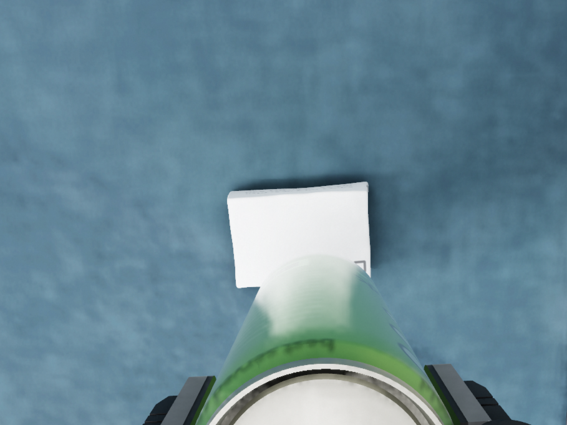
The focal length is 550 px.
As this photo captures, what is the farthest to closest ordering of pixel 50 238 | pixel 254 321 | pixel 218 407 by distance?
pixel 50 238, pixel 254 321, pixel 218 407

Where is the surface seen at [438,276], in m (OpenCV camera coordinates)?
(0.092, 0.037, 0.318)

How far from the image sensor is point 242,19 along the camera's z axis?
291mm

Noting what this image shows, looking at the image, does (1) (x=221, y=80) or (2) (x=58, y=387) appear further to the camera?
(2) (x=58, y=387)

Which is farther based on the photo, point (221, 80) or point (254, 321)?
point (221, 80)

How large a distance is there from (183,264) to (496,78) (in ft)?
0.67

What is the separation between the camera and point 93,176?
30.7 centimetres

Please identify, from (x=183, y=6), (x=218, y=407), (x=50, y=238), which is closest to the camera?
(x=218, y=407)

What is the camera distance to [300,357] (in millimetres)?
107

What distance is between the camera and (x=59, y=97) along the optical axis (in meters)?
0.30

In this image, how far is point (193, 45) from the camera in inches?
11.55

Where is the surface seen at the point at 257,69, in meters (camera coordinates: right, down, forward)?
(-0.013, -0.076, 0.296)

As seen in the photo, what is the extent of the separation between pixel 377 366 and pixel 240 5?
23.3 cm

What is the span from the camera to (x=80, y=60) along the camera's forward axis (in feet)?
0.97

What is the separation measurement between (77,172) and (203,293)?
0.315 feet

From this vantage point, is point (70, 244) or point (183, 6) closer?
point (183, 6)

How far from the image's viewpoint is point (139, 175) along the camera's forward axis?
30.7 centimetres

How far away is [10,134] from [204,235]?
0.12 meters

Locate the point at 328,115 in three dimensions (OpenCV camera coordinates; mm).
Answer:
(25, -53, 300)

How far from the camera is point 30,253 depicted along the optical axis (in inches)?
12.45

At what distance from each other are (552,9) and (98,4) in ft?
0.78

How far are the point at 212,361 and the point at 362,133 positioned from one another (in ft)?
0.52

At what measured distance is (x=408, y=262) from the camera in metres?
0.32
